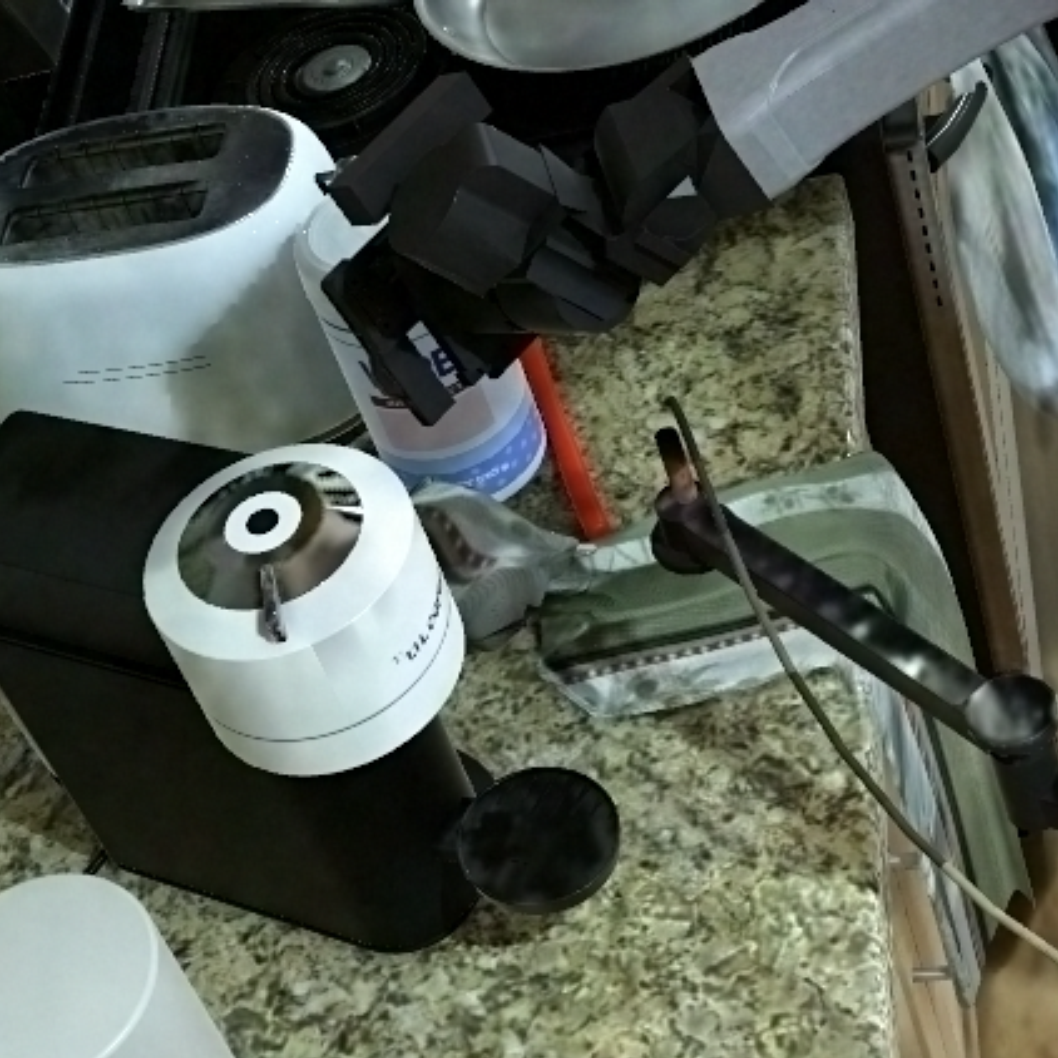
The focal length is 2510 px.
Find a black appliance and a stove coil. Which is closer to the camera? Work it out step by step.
Black appliance: at (234, 690), depth ≈ 122.0 cm
Stove coil: at (322, 73), depth ≈ 188.3 cm
Comparison: 122.0 < 188.3
Answer: black appliance
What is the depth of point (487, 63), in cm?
174.0
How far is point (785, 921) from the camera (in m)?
1.347
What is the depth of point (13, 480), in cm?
133.9
